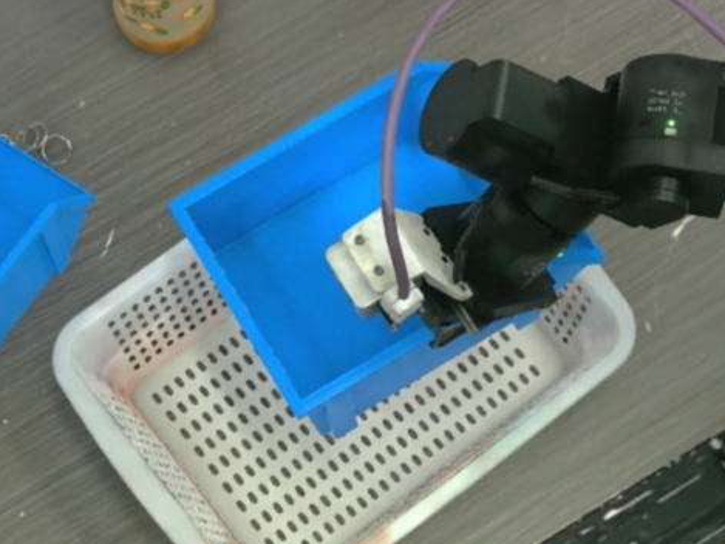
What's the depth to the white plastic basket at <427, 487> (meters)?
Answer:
That's 1.33 m.
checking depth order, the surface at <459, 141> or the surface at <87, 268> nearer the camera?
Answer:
It looks like the surface at <459, 141> is nearer.
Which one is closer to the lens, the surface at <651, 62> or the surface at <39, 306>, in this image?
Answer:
I'd say the surface at <651, 62>.
